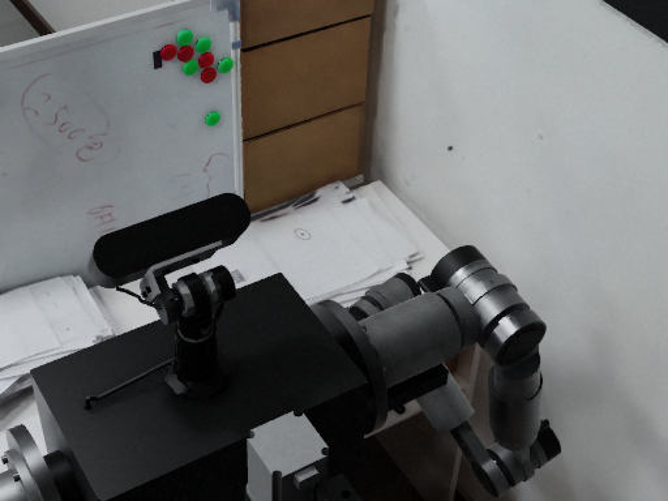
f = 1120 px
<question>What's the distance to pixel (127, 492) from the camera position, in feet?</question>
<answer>About 3.3 feet.</answer>
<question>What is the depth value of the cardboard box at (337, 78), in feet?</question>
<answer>About 6.7 feet.</answer>
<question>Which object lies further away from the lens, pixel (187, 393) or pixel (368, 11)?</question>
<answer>Pixel (368, 11).</answer>
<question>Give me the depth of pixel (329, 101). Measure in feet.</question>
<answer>About 6.8 feet.</answer>
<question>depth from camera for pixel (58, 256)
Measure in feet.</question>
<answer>About 6.2 feet.</answer>
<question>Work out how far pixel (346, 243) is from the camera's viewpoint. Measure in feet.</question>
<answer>About 6.8 feet.</answer>
